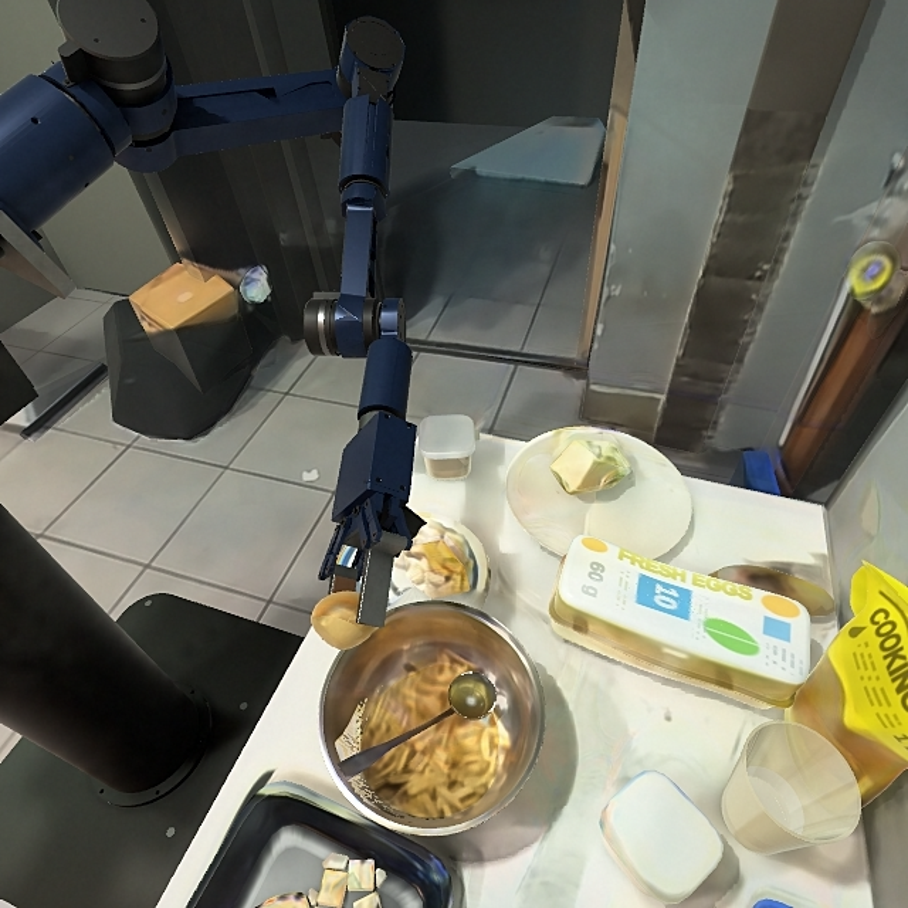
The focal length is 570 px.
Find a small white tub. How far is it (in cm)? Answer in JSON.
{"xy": [659, 856], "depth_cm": 46.3}
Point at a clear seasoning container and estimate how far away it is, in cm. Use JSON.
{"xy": [450, 444], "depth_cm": 80.9}
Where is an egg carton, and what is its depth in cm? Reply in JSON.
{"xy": [731, 653], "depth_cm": 55.0}
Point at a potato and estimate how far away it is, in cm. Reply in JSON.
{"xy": [341, 610], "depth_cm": 42.8}
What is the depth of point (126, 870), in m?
0.823
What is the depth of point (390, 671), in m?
0.630
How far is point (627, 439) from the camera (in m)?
0.863
